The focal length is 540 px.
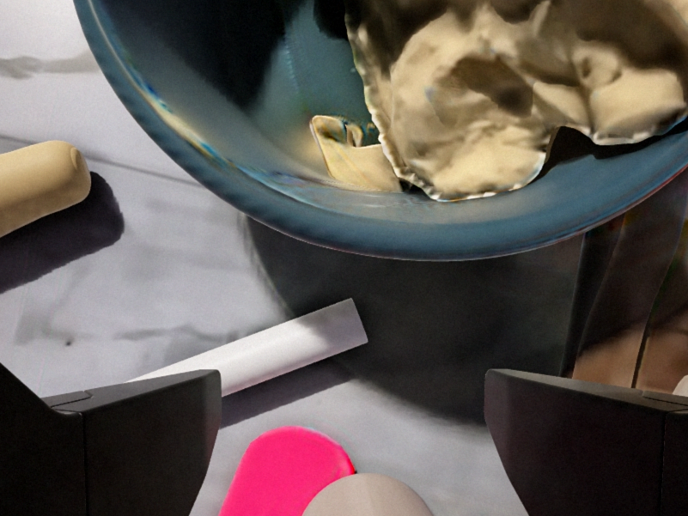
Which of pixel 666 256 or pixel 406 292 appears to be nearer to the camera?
pixel 666 256

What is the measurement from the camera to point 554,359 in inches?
9.46

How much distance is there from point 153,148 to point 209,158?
0.103 m

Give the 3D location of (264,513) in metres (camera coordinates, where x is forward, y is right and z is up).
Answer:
(0.228, -0.034, -0.109)

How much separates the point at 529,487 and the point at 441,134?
0.470ft

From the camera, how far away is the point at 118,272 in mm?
240

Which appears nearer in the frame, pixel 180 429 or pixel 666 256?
pixel 180 429

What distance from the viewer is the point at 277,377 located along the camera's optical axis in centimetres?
23.7

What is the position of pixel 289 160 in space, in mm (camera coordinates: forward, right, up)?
(220, -23, 40)

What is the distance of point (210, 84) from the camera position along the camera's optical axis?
0.213m

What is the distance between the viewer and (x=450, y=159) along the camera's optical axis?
210 millimetres

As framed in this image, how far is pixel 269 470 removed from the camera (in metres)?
0.230

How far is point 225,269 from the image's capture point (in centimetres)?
24.1

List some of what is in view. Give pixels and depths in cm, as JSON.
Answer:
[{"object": "white rolling pin", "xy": [244, 356], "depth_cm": 21.8}, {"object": "light dough scrap", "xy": [375, 173], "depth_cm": 23.3}]

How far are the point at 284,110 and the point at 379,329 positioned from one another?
0.350ft

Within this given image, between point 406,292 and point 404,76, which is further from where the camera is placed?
point 406,292

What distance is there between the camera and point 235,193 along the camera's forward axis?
15.7cm

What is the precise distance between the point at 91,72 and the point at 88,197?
58mm
